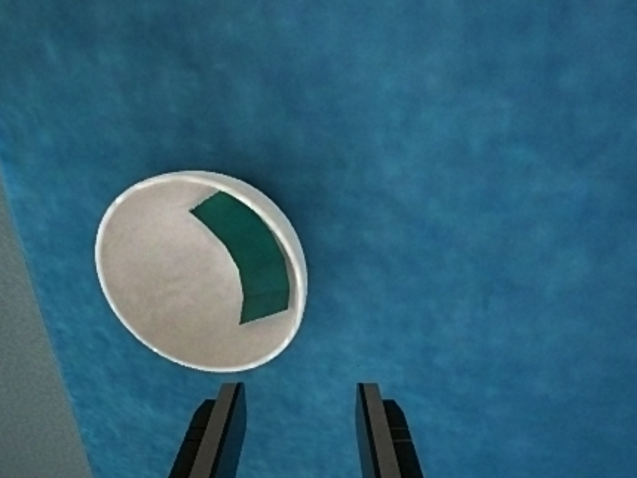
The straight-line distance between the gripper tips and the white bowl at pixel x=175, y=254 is 5.9 inches.
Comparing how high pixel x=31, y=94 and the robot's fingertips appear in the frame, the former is higher.
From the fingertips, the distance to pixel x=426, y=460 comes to 9.0 inches.
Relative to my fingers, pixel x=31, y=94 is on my left.
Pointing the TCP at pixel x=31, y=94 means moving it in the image up.
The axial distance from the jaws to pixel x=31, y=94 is 6.0 inches.
